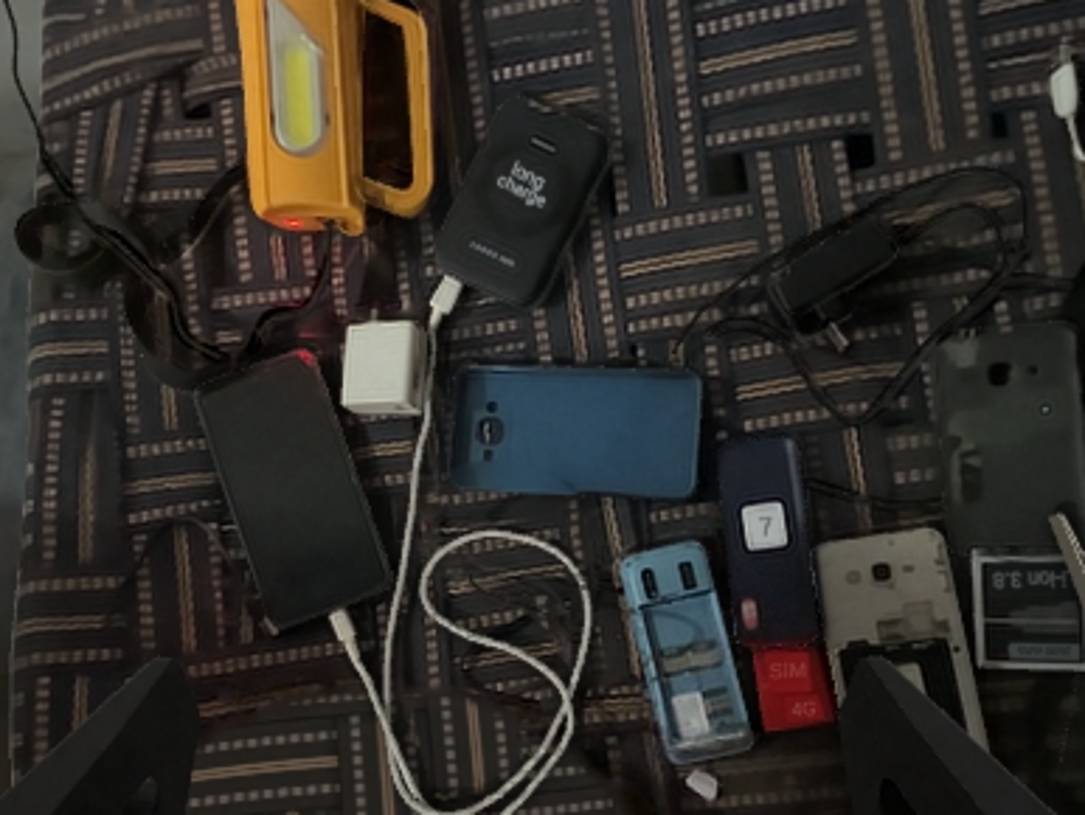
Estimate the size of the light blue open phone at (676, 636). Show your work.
Actual size ≈ 12.1 cm
Endpoints: (655, 548), (707, 758)
Size in pixels = √((707 - 655)² + (758 - 548)²) = 216 px
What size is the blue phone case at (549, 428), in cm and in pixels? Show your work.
Actual size ≈ 14.4 cm
Endpoints: (452, 425), (699, 435)
Size in pixels = √((699 - 452)² + (435 - 425)²) = 247 px
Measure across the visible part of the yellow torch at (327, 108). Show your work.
Actual size ≈ 10.6 cm
Endpoints: (245, 114), (432, 101)
Size in pixels = √((432 - 245)² + (114 - 101)²) = 187 px
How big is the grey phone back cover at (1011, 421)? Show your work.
Actual size ≈ 12.1 cm
Endpoints: (1006, 326), (1018, 553)
Size in pixels = √((1018 - 1006)² + (553 - 326)²) = 227 px
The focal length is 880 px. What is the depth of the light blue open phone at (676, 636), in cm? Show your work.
Depth = focal length × actual size / size in pixels = 880 × 12.1 / 216 = 49.3 cm
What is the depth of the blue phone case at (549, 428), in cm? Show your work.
Depth = focal length × actual size / size in pixels = 880 × 14.4 / 247 = 51.3 cm
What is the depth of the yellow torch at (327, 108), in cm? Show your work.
Depth = focal length × actual size / size in pixels = 880 × 10.6 / 187 = 49.9 cm
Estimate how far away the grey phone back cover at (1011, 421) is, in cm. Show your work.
Depth = focal length × actual size / size in pixels = 880 × 12.1 / 227 = 46.9 cm
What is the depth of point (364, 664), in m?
0.519
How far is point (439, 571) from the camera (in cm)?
52.7
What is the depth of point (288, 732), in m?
0.507
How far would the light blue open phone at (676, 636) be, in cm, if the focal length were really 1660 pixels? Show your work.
Depth = focal length × actual size / size in pixels = 1660 × 12.1 / 216 = 93.0 cm
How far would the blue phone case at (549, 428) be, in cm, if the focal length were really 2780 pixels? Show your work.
Depth = focal length × actual size / size in pixels = 2780 × 14.4 / 247 = 162.1 cm
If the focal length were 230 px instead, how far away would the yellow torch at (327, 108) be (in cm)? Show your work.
Depth = focal length × actual size / size in pixels = 230 × 10.6 / 187 = 13.0 cm
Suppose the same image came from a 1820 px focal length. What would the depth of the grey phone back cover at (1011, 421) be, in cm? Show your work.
Depth = focal length × actual size / size in pixels = 1820 × 12.1 / 227 = 97.0 cm
